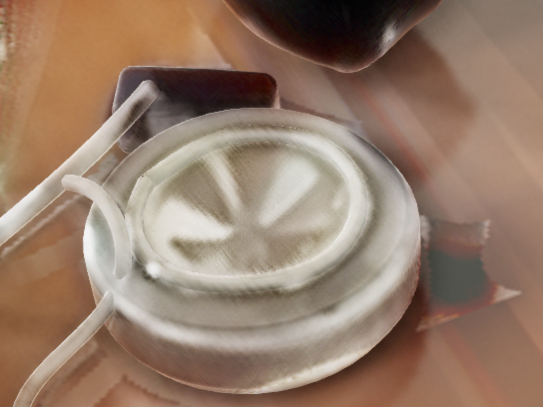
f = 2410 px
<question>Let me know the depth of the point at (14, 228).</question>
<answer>19 inches</answer>
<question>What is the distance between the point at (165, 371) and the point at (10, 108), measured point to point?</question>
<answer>4 inches</answer>
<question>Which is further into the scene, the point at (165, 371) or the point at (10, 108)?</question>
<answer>the point at (10, 108)</answer>
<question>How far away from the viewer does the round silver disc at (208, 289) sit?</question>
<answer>18 inches</answer>
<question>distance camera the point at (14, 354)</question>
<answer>19 inches</answer>
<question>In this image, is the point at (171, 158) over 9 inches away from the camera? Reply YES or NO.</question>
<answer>YES</answer>
